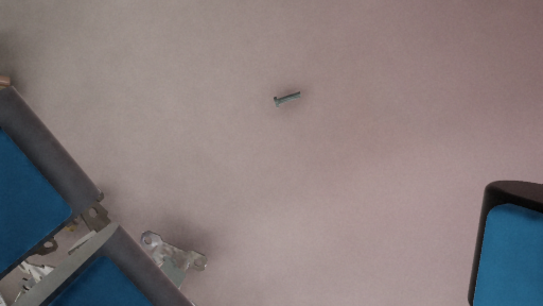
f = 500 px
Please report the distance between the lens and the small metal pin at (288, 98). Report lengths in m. About 0.230 m.
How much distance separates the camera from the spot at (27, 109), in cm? About 8.6 cm.
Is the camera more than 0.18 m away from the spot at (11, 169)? No.
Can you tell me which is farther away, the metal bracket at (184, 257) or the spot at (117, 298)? The metal bracket at (184, 257).
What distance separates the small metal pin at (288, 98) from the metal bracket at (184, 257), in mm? About 90 mm.
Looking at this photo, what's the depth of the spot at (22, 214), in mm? About 79 mm.
